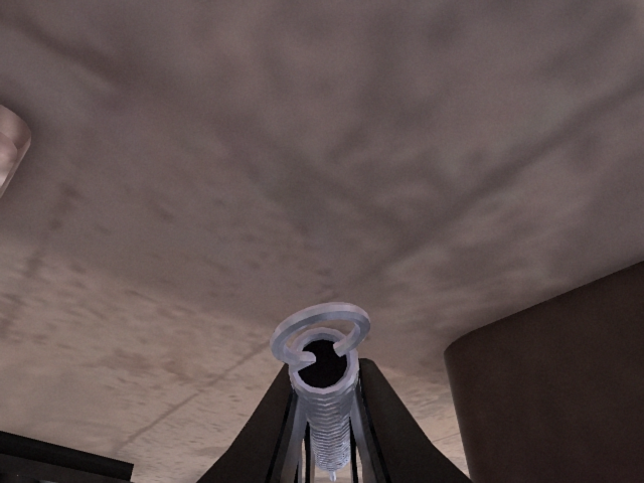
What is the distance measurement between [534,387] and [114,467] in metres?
0.326

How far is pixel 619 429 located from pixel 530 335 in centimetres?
4.4

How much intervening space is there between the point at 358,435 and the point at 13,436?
312 millimetres

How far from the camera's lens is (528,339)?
172 mm

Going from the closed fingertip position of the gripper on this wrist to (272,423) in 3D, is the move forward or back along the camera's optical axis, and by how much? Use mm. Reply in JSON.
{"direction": "back", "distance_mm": 27}

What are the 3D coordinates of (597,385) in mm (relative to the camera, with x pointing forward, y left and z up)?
(147, -99, -52)

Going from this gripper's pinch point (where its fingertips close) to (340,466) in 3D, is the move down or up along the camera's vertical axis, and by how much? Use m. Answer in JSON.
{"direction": "down", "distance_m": 0.031}

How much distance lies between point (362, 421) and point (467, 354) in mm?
137

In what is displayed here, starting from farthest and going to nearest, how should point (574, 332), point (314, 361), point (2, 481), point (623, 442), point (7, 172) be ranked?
point (2, 481) > point (574, 332) > point (623, 442) > point (7, 172) > point (314, 361)

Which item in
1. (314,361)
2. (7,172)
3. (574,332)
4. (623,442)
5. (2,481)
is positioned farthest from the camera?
(2,481)

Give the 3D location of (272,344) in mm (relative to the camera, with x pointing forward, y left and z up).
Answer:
(64, 8, -16)

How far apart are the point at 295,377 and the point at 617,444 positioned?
0.416 ft

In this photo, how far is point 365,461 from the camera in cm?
6.3

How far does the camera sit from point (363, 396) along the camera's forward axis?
0.250 ft

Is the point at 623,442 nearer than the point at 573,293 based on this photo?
Yes

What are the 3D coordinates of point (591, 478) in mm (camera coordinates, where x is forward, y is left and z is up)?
(136, -89, -79)

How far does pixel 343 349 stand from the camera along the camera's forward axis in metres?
0.072

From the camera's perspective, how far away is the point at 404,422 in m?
0.066

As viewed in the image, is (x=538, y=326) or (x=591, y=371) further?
(x=538, y=326)

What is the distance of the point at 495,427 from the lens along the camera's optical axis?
0.540 feet

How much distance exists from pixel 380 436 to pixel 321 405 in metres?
0.015

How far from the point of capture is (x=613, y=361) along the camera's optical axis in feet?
0.484

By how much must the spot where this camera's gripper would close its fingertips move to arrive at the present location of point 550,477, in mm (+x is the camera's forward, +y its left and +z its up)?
(49, -80, -50)

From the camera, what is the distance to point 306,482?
0.266 feet

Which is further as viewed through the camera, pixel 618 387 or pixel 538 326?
pixel 538 326

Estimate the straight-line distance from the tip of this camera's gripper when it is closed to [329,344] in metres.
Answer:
0.021

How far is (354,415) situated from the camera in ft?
0.257
